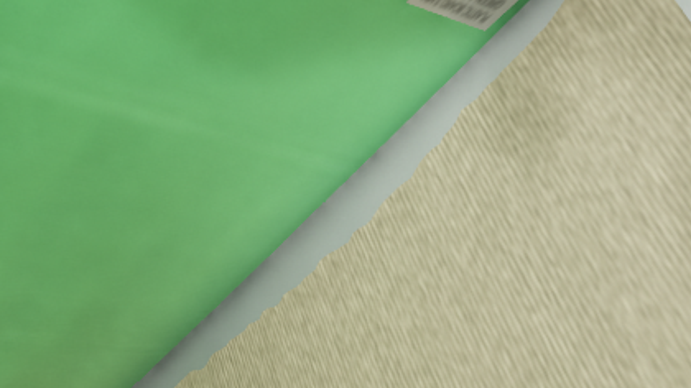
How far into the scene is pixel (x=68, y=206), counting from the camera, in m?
Maybe 0.201 m.
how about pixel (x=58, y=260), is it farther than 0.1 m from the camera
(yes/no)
yes
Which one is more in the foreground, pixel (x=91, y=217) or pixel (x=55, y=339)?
Pixel (x=91, y=217) is in front.
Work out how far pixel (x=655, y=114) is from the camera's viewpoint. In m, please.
0.182 m from the camera.
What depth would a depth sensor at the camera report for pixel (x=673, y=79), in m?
I'd say 0.180 m.
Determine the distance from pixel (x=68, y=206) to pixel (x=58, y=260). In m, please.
Best guess: 0.022 m.
